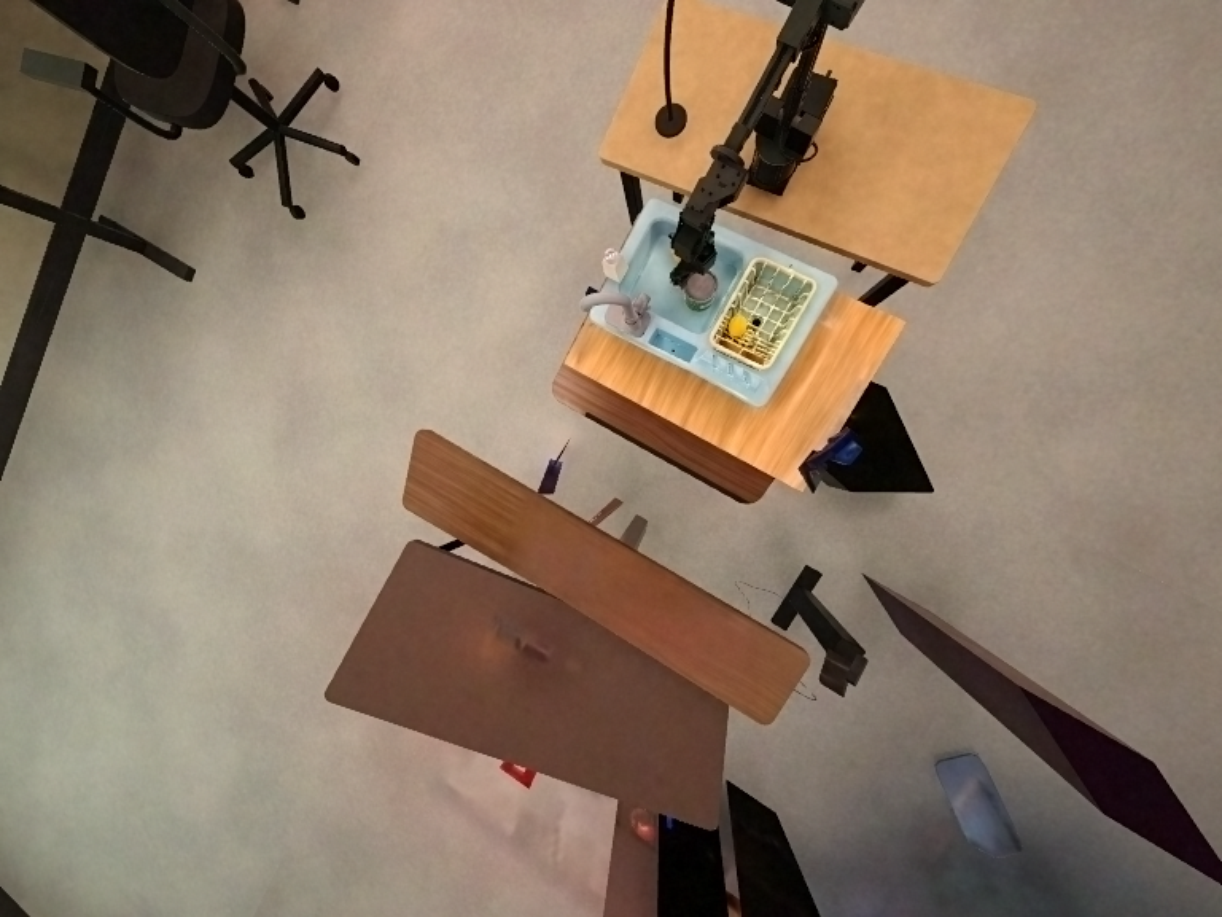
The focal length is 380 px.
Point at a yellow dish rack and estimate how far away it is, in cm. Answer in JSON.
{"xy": [754, 358], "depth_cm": 75.6}
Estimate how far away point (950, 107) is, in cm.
76.8
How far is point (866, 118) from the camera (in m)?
0.795
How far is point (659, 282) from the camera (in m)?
0.805
